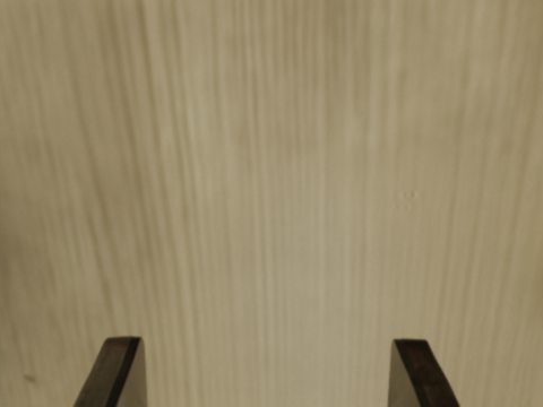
Query: Work out how far the surface at <445, 174> is from the camera's viewpoint. (Unit: millimeters)
Result: 219
Query: The surface at <188, 254> closer than 180 millimeters to the lens? (Y/N)
Result: N
Query: Let me know the depth of the surface at <201, 280>. (Unit: millimeters)
Result: 235
Query: Figure out whether the surface at <296, 55> or the surface at <183, 296> is nearer the camera.
Result: surface at <296, 55>
Query: What distance is the surface at <527, 84> from the camera at? (Unit: millimeters)
Result: 206
Query: How far does the surface at <207, 176> lie from the point of view of this shot? (Unit: millimeters)
Result: 218
